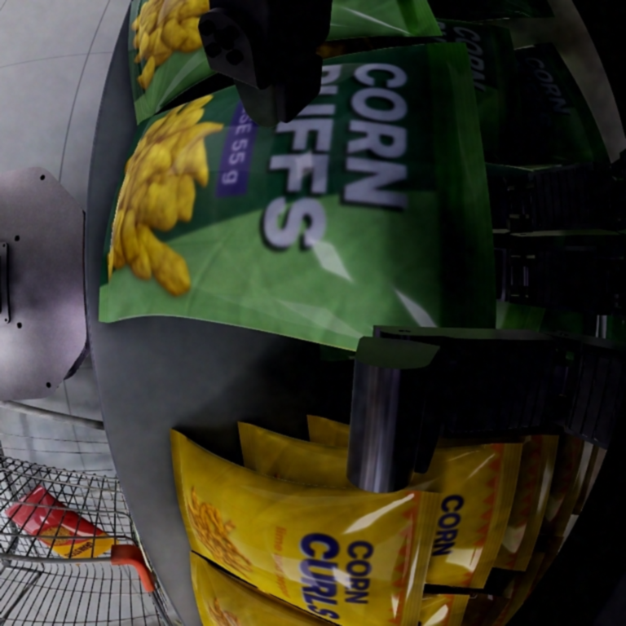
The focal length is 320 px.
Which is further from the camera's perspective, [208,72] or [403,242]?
[208,72]

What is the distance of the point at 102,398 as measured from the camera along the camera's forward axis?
0.645 ft

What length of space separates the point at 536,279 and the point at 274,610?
10.92 inches

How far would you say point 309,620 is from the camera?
0.162 m

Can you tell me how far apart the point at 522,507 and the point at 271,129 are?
0.269m

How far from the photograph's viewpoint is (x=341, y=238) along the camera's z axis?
0.109 m

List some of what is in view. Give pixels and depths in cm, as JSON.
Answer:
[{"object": "shopping cart", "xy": [127, 550], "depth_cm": 30.3}, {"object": "yellow corn snack packet", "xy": [247, 528], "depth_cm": 15.4}]

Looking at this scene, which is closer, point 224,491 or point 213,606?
point 224,491

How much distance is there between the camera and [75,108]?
0.788 meters

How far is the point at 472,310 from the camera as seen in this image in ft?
0.346

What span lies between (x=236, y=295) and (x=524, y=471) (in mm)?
207

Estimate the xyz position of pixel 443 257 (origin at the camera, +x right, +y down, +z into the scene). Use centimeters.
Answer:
(4.6, -2.0, 10.7)

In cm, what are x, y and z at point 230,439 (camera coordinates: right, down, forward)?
(-6.6, 10.2, 24.1)

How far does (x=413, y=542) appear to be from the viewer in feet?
0.418

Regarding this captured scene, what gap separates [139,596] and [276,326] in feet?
5.526

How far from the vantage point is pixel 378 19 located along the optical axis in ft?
0.443

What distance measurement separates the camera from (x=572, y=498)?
0.177m

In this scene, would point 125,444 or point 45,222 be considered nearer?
point 125,444
